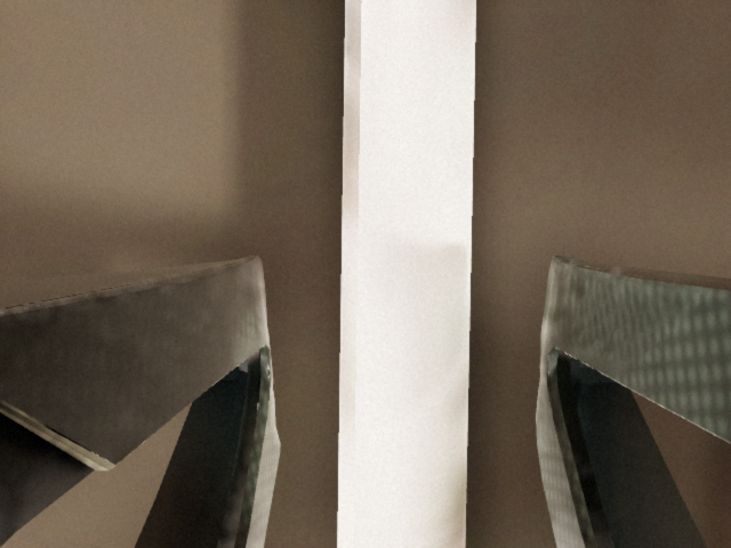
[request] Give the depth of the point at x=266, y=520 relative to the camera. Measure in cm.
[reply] 7.2 centimetres
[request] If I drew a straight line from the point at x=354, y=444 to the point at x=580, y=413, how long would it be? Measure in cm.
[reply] 3.9 centimetres
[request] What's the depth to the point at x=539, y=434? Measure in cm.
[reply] 7.6 centimetres
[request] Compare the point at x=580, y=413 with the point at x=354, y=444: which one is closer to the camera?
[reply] the point at x=580, y=413
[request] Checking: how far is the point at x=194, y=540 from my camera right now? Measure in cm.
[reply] 6.2 centimetres
